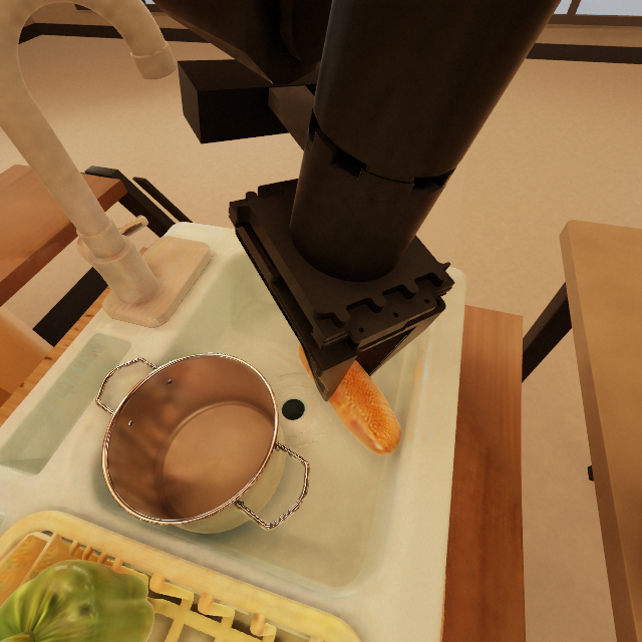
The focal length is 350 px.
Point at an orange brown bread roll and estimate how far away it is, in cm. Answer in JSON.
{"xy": [349, 406], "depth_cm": 21.4}
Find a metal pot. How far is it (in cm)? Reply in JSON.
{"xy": [195, 426], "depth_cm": 26.1}
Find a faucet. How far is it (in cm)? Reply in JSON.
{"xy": [180, 260], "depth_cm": 28.0}
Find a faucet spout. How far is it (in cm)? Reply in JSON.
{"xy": [94, 228], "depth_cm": 20.9}
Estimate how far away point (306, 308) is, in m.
0.153
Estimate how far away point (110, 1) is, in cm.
16.2
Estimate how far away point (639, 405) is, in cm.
30.9
